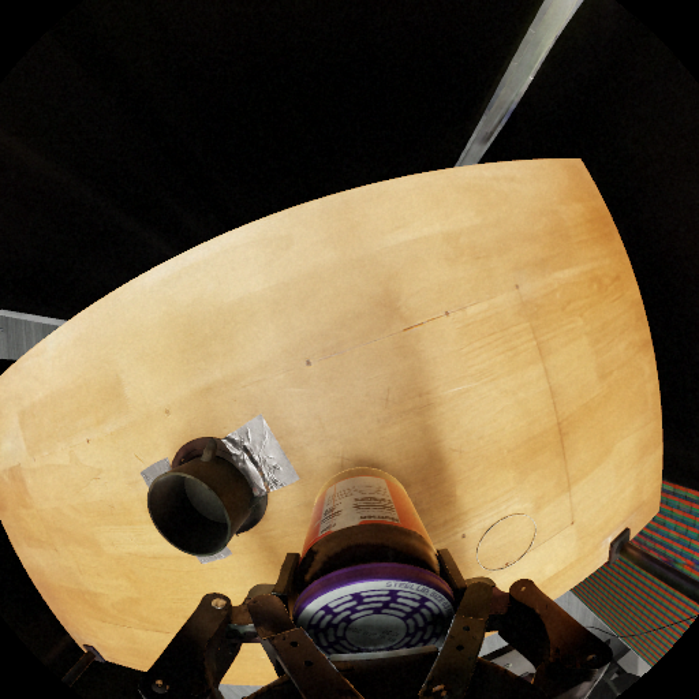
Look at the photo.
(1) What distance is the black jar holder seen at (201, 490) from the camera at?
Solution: 10 inches
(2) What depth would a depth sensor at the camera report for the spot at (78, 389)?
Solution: 10 inches
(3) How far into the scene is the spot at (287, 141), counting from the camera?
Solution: 18 inches
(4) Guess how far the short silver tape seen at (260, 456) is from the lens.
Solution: 10 inches
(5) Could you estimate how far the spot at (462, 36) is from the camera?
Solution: 10 inches
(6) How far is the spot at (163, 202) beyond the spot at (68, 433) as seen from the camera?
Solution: 7 inches
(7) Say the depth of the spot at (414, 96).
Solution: 16 inches
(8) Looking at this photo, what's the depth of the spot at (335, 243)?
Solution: 11 inches
